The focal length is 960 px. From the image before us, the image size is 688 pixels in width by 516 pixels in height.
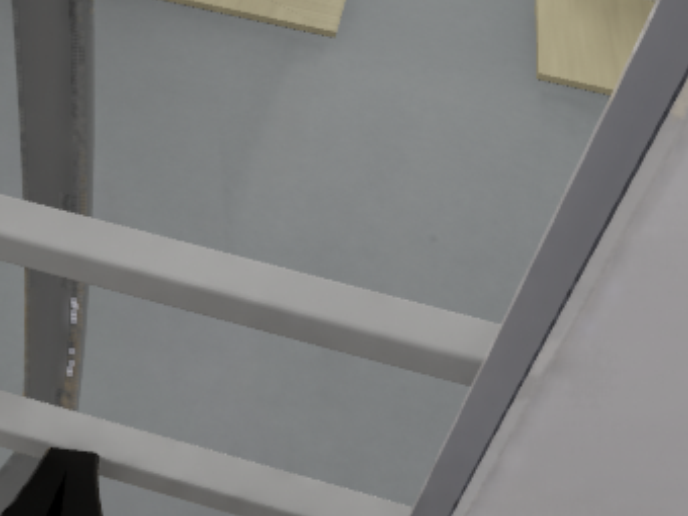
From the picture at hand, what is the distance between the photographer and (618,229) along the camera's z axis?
0.377ft

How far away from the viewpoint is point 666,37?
0.383ft

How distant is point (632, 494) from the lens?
13.9 centimetres

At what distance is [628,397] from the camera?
128 mm

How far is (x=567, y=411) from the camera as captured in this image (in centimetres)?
13.1

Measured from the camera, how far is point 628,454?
0.134 meters

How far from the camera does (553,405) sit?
131mm

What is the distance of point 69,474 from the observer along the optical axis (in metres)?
0.221
